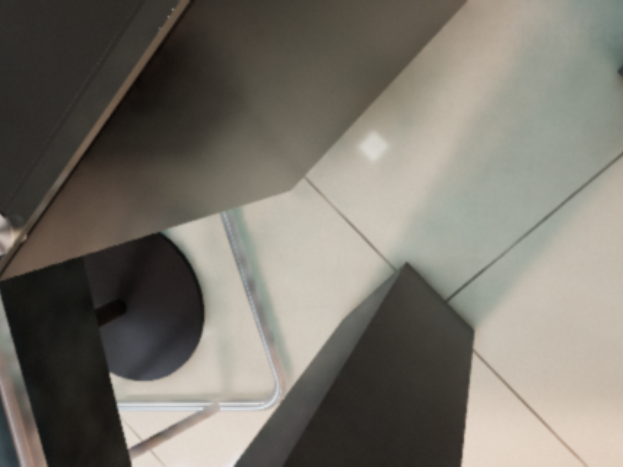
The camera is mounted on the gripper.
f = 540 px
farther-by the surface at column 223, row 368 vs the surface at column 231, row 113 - 56 cm.
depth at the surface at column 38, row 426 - 52 cm.
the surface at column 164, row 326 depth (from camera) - 94 cm.
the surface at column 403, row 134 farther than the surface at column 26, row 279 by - 25 cm.
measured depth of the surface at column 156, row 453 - 104 cm.
